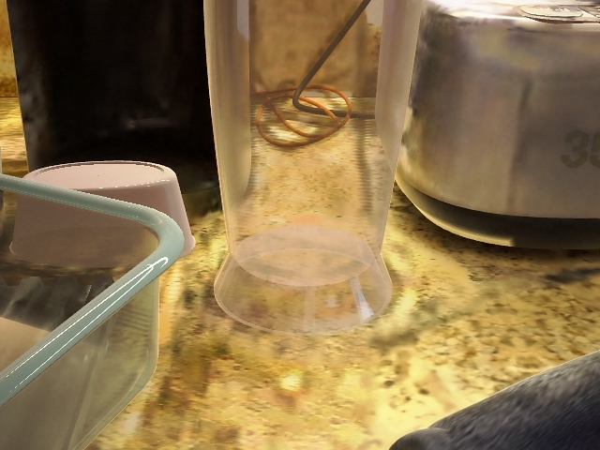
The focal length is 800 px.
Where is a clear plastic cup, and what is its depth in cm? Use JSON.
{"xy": [287, 78], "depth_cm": 31.4}
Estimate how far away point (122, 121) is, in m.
0.528
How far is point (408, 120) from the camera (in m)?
0.453
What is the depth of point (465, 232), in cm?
44.2
